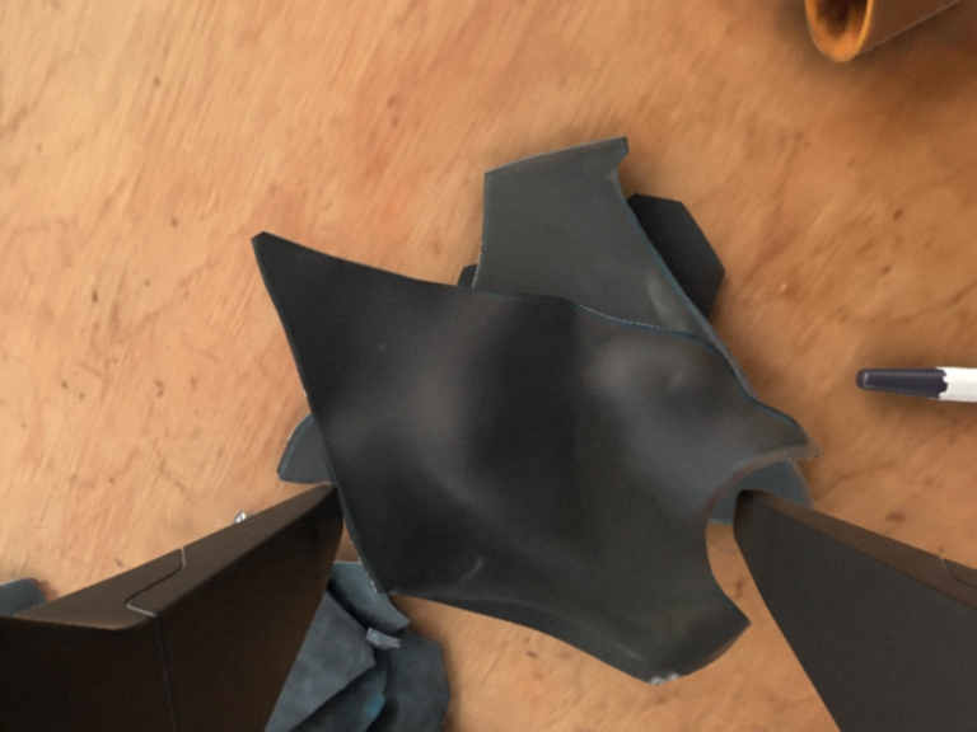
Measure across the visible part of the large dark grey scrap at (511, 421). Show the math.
Physical span ≈ 7.0 cm
Opposite edges: (450, 606), (554, 296)
Span in the image = √((554 - 450)² + (606 - 296)²) = 327 px
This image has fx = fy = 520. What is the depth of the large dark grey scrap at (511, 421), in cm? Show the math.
Depth = focal length × physical span / span in the image = 520 × 7.0 / 327 = 11.1 cm
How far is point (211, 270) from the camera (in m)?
0.153
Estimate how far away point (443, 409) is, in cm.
9.6
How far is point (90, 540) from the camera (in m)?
0.186
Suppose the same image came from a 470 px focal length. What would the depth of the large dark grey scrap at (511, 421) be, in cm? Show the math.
Depth = focal length × physical span / span in the image = 470 × 7.0 / 327 = 10.1 cm
